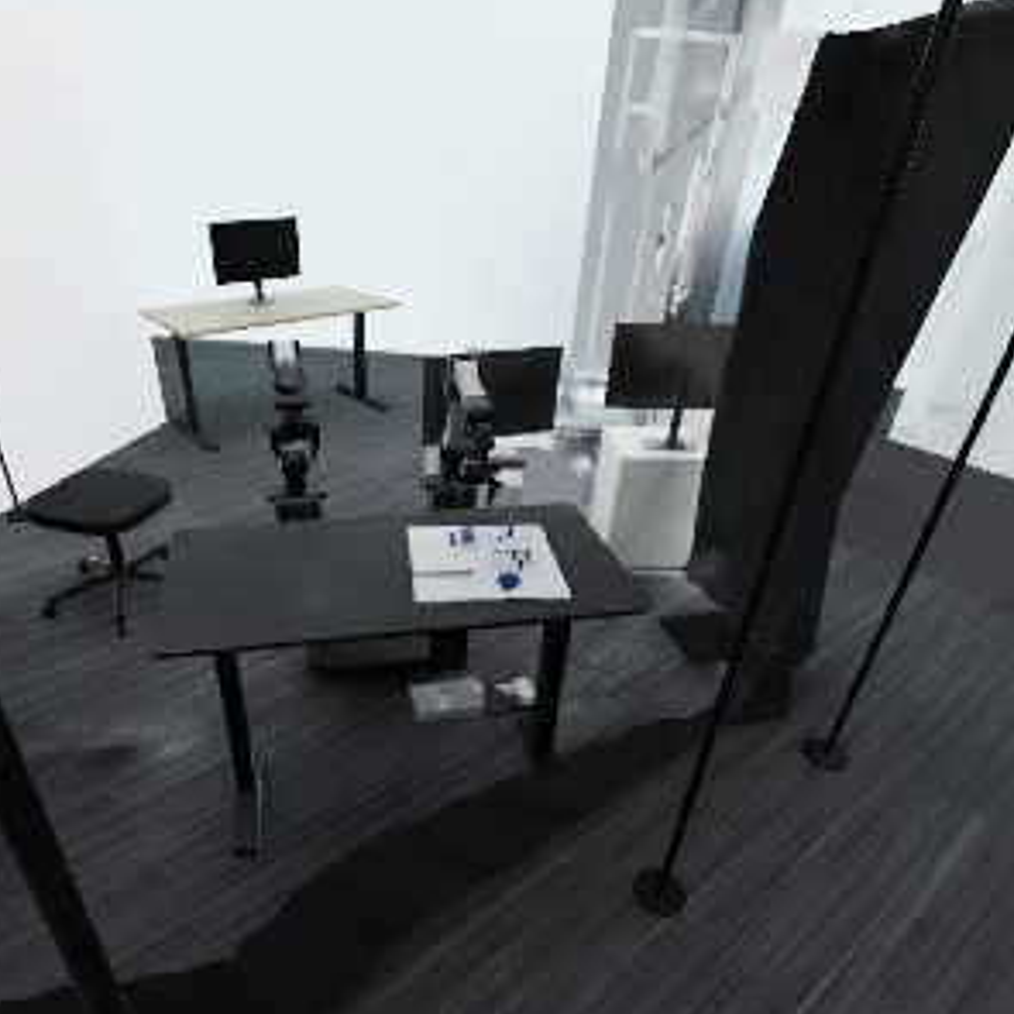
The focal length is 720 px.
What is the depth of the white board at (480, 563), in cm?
192.3
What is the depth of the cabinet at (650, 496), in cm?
319.5
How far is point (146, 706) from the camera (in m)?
2.55
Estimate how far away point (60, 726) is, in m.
2.46
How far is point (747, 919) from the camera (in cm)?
188.4
